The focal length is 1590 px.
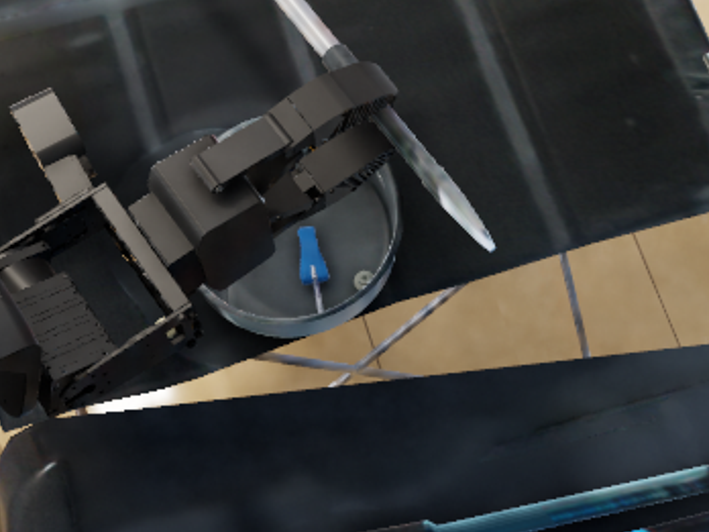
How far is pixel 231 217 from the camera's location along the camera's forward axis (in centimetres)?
88.3

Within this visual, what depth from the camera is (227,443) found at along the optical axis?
1.149m

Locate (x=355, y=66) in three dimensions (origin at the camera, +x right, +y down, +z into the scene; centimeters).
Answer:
(0.1, -11.5, 91.7)

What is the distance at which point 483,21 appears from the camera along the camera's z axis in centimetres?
118.2

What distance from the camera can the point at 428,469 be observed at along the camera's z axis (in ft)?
3.705

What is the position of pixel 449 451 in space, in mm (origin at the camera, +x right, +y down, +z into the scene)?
(68, 133, 1134)

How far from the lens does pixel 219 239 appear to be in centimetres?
89.3

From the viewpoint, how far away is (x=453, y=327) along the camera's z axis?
5.433ft

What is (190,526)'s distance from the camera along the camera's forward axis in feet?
3.681

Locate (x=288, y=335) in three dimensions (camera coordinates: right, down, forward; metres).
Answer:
(-0.044, 0.046, 1.071)

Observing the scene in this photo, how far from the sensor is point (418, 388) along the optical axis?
115.6 centimetres

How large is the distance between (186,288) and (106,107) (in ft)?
0.930

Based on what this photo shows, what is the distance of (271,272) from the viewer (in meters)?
1.100
